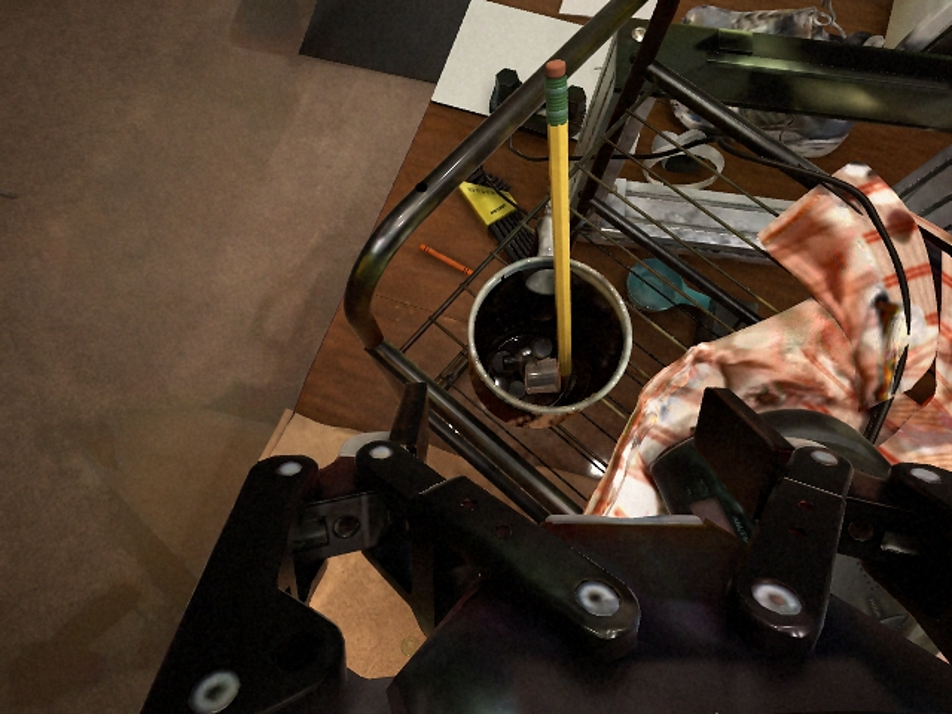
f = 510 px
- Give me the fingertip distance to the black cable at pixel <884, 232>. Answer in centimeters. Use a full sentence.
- From the end effector fingertips to the black cable at pixel <884, 232> it is 27.7 cm.
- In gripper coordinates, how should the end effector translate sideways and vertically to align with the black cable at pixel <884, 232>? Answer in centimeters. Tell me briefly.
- Go 22.6 cm to the right and 3.3 cm up.
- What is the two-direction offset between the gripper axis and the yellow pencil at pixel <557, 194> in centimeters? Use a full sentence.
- For the TCP to aim directly at the yellow pencil at pixel <557, 194>, the required in-plane correction is 0.6 cm to the right and 6.2 cm up.
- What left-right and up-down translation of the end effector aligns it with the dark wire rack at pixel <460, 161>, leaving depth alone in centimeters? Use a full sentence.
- Aligning the claw with the dark wire rack at pixel <460, 161> in the gripper frame takes 3.3 cm to the left and 7.4 cm up.
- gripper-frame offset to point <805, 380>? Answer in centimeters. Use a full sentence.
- It's 15.5 cm to the right, 3.8 cm down and 9.5 cm forward.
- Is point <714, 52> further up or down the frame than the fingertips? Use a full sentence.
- In the frame, point <714, 52> appears further up.
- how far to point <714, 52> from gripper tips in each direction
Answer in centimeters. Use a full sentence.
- The gripper-frame move from the fingertips to point <714, 52> is 18.4 cm to the right, 15.9 cm up and 33.9 cm forward.
